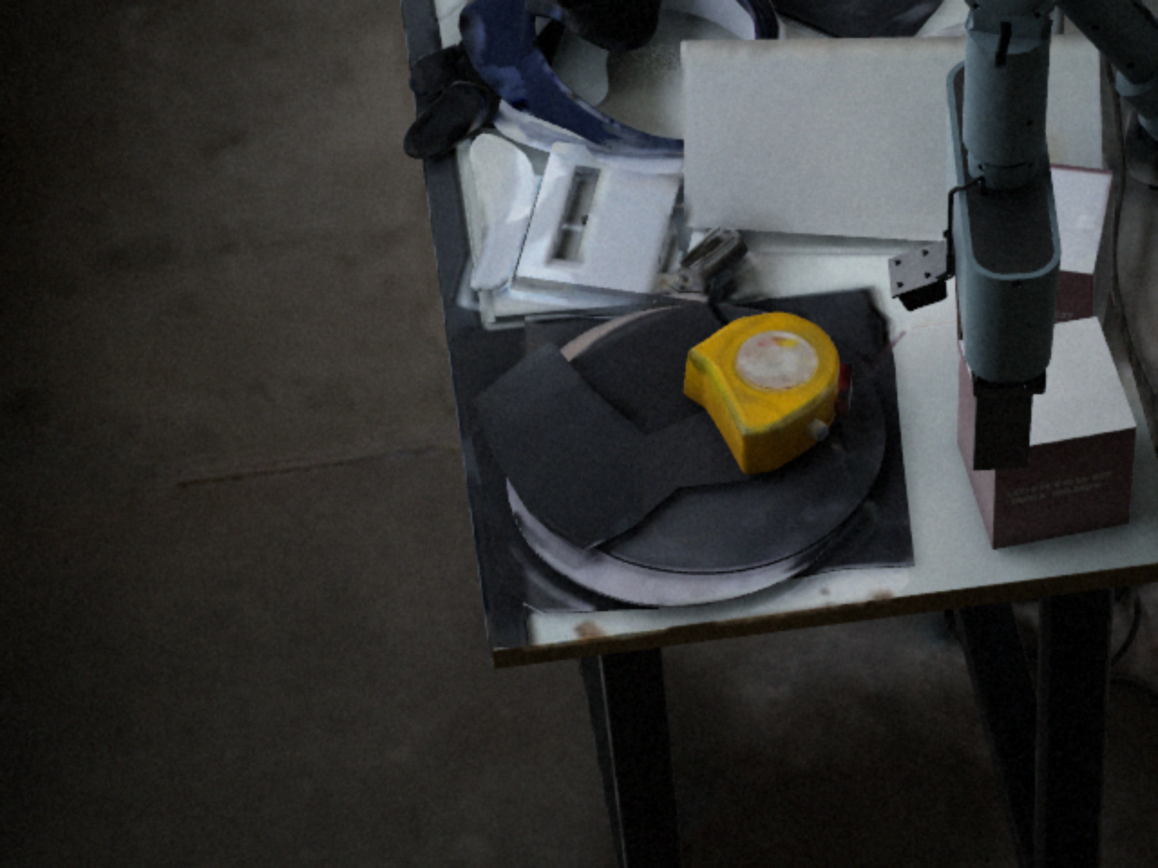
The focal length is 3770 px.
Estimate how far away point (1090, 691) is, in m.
2.513
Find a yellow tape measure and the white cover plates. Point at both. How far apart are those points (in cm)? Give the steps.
Yellow tape measure: at (769, 387), depth ≈ 225.8 cm
White cover plates: at (505, 176), depth ≈ 244.8 cm
Offset in the image plane ≈ 21.4 cm
Depth offset = 244.8 - 225.8 = 19.0 cm
Distance = sqrt(offset in the image plane^2 + depth offset^2) = sqrt(21.4^2 + 19.0^2) = 28.6 cm
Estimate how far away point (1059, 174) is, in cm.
230.9
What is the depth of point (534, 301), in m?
2.390
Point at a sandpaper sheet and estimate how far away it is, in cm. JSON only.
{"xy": [560, 478], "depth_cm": 227.4}
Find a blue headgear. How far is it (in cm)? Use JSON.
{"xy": [529, 87], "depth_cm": 248.2}
